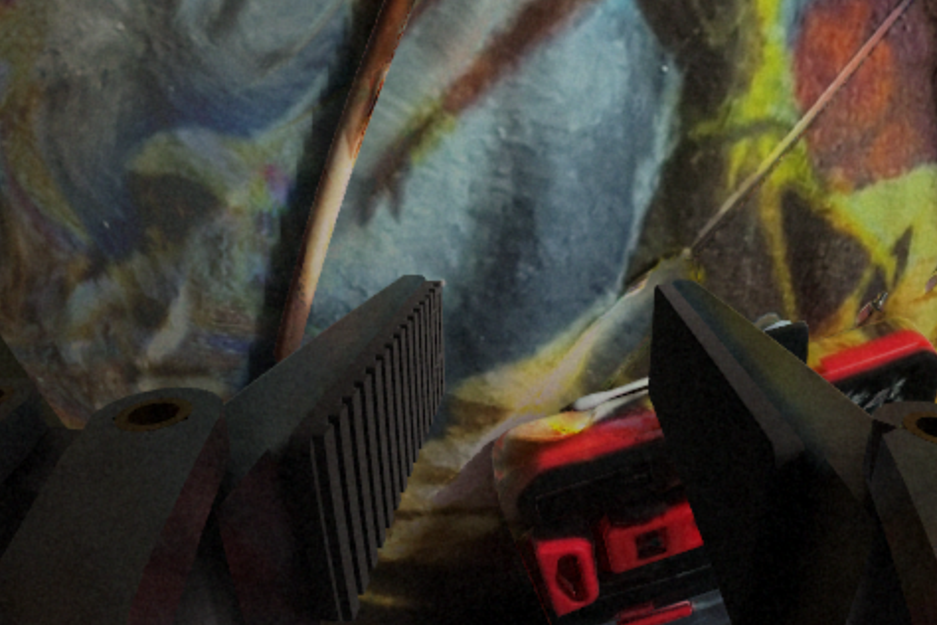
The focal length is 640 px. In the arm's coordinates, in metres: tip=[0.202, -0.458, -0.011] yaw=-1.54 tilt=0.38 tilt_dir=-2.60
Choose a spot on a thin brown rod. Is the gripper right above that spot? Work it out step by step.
Thin brown rod: at (309, 248)
Spot straight below the gripper: (503, 200)
Gap right in the image: about -0.050 m
Gap up in the image: about -0.004 m
Image right, in the arm's axes = (cos(yaw), sin(yaw)) = (cos(-1.54), sin(-1.54)) = (0.031, -1.000)
Image up, in the arm's axes = (-sin(yaw), cos(yaw)) = (1.000, 0.031)
Move = gap right * image right + gap up * image up = -0.050 * (0.031, -1.000) + (-0.004) * (1.000, 0.031) = (-0.006, 0.050) m
New position = tip + move = (0.202, -0.458) + (-0.006, 0.050) = (0.196, -0.408) m
Distance to move = sqrt((-0.006)^2 + 0.050^2) = 0.050 m
Lined up (within 0.02 m)? 0.050 >= 0.02, so no
